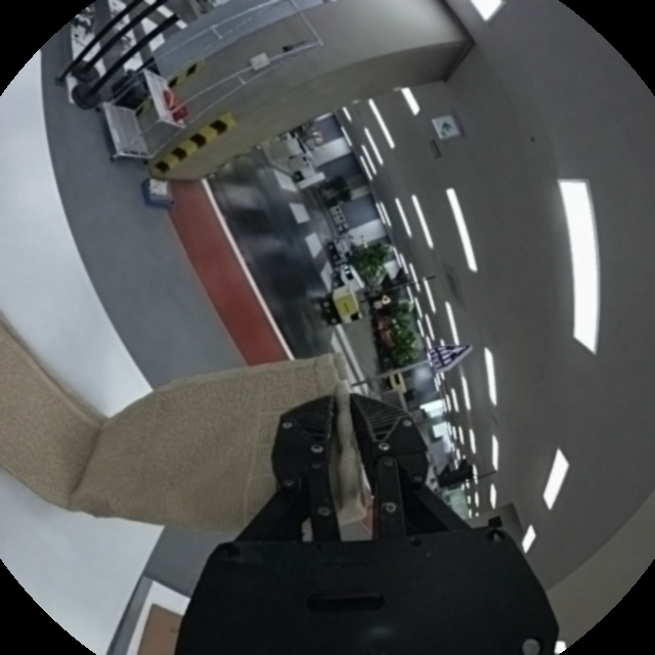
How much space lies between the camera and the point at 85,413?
296 mm

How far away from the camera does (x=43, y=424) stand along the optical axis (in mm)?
219

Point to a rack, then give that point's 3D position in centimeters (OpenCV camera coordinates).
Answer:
[163, 118], at (-103.3, -131.7, 116.4)

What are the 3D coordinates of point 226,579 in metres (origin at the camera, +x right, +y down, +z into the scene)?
(-0.023, 0.057, 0.041)

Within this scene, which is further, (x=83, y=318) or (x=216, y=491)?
(x=83, y=318)

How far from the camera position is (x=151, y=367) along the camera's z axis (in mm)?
1304

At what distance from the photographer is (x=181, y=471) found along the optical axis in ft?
0.59

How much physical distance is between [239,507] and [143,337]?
152.6 cm

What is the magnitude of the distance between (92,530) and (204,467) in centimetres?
33.8

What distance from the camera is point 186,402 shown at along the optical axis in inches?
9.24

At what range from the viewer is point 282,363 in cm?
26.0

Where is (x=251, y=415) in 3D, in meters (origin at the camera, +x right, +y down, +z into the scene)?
(-0.063, 0.072, 0.214)

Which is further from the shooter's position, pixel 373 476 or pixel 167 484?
pixel 167 484

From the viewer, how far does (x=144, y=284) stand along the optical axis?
4.664ft

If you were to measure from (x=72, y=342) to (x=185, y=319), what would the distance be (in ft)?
4.88

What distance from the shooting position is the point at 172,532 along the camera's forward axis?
0.95 metres

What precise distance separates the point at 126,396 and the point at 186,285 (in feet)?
5.33

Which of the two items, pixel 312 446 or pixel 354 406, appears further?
pixel 354 406

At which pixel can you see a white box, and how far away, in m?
(181,604), 0.662 m
